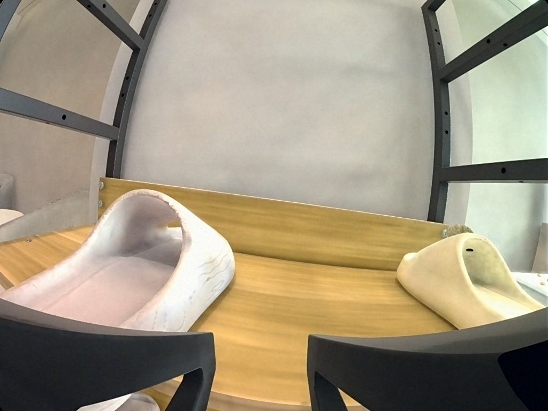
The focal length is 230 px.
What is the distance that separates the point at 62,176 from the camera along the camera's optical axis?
1081 mm

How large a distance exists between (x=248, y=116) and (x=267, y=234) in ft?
0.62

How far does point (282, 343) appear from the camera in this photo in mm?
129

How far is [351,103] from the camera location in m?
0.34

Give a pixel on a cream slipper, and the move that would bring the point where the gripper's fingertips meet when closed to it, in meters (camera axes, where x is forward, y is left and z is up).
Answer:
[479,281], offset (0.121, -0.241, -0.040)

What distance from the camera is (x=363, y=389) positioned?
24 millimetres

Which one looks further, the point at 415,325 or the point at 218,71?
the point at 218,71

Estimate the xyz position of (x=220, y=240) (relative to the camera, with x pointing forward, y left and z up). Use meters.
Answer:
(0.210, 0.049, -0.032)

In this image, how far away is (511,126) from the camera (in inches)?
35.19

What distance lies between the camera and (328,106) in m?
0.35

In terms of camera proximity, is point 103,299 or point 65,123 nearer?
point 103,299

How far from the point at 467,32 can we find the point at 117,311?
6.445 feet

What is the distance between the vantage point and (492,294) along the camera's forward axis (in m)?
0.15

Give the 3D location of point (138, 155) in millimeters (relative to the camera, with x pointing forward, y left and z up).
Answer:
(371, 245, 90)

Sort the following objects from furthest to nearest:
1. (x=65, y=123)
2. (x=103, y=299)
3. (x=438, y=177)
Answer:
(x=438, y=177), (x=65, y=123), (x=103, y=299)

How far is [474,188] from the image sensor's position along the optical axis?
95.3cm

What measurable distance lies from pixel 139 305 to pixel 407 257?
0.918 feet

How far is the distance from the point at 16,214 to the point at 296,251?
180.4 cm
